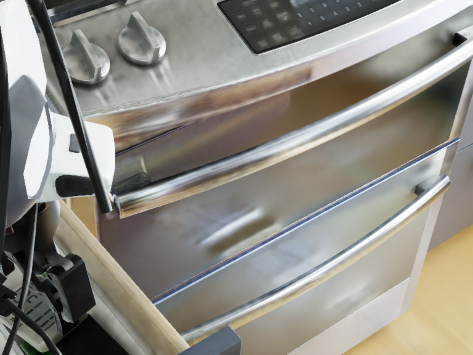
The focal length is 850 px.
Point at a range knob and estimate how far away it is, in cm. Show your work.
Pixel: (82, 57)
Opposite edges: (66, 46), (103, 79)
Size in pixels = √((103 - 66)² + (79 - 46)²) = 50 px
True size ≈ 5.2 cm
Distance from the camera = focal length · true size / size in pixels = 850 · 5.2 / 50 = 88.4 cm
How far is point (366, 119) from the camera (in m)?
1.107
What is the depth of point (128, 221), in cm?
102.6
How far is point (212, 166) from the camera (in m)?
0.994
